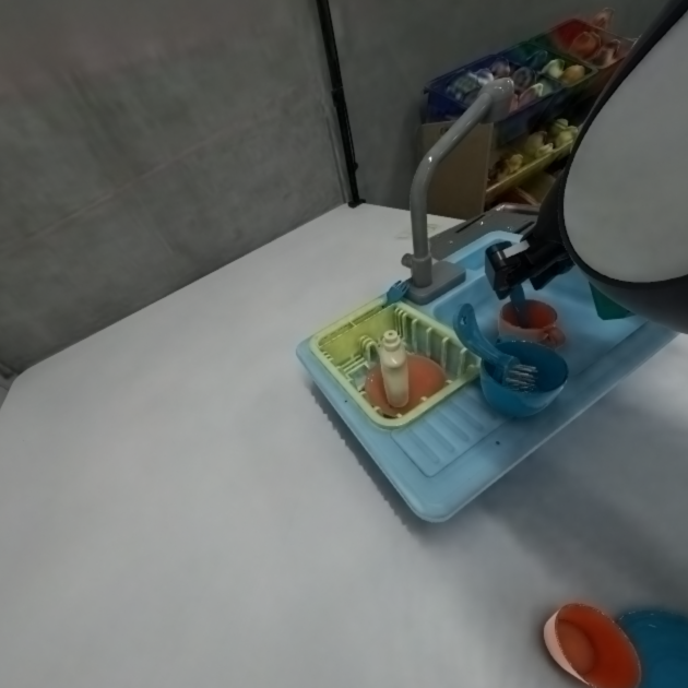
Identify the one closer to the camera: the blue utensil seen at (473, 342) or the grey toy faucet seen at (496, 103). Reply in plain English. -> The blue utensil.
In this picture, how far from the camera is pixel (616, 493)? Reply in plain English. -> I'd say 11.0 inches.
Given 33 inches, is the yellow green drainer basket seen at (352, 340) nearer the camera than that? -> yes
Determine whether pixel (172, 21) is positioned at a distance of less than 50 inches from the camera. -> yes
